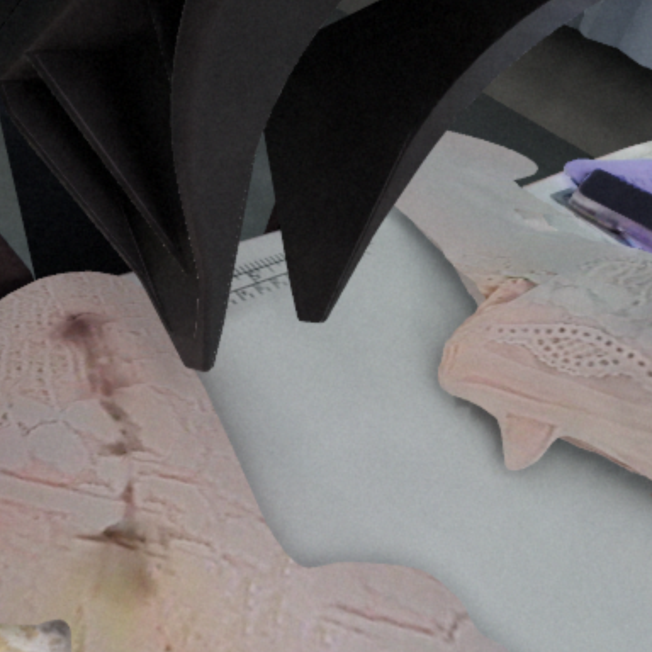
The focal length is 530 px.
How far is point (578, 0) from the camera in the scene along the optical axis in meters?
0.109

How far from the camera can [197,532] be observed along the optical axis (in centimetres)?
15.9

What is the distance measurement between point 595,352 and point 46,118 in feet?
0.674

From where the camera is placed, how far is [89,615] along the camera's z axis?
13.6cm

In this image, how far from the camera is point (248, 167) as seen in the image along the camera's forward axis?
0.103 meters

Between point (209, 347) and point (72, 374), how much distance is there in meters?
0.082

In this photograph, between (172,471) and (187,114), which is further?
(172,471)

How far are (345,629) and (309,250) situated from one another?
0.372 ft

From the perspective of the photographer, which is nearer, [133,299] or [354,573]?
[354,573]

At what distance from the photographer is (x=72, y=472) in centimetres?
16.5

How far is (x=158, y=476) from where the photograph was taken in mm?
170

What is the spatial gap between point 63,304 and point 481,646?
0.643ft

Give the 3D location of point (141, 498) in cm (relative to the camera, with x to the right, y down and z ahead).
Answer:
(-5.7, 5.4, 16.3)

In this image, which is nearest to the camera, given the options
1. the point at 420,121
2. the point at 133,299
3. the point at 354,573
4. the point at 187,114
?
the point at 187,114

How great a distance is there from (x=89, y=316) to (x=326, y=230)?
11.2 centimetres

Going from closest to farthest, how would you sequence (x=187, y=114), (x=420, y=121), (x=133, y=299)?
1. (x=187, y=114)
2. (x=420, y=121)
3. (x=133, y=299)

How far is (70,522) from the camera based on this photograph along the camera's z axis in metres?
0.154

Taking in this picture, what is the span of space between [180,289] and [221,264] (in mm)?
22

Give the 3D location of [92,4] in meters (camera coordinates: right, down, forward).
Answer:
(-0.035, -0.048, 0.090)

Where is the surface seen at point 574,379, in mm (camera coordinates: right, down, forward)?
(103, 23, 215)

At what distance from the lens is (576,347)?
0.224 meters

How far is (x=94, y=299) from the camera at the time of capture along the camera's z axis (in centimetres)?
22.5
